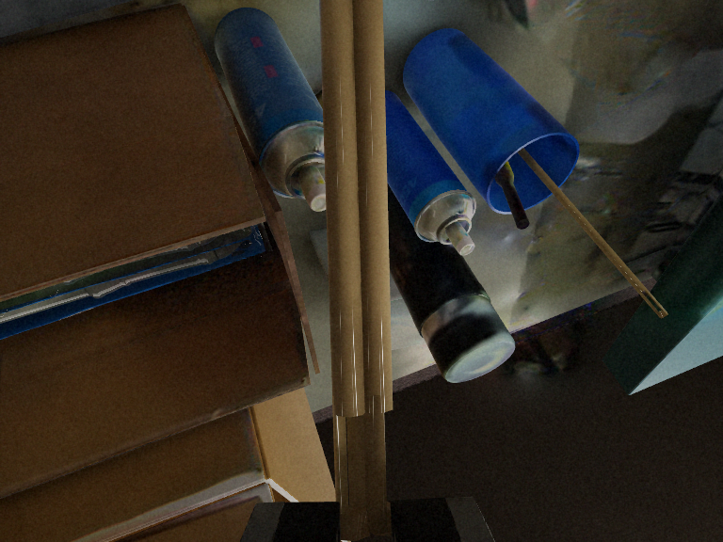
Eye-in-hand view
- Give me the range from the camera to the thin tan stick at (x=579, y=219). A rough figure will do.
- The thin tan stick at (x=579, y=219) sits about 14 inches away.
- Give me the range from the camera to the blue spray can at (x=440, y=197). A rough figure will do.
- The blue spray can at (x=440, y=197) sits about 14 inches away.
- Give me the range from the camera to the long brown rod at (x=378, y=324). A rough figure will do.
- The long brown rod at (x=378, y=324) sits about 3 inches away.
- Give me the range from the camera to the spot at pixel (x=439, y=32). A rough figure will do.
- The spot at pixel (x=439, y=32) sits about 16 inches away.
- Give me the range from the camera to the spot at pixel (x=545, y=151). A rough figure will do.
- The spot at pixel (x=545, y=151) sits about 15 inches away.
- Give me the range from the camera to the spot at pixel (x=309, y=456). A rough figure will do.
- The spot at pixel (x=309, y=456) sits about 23 inches away.
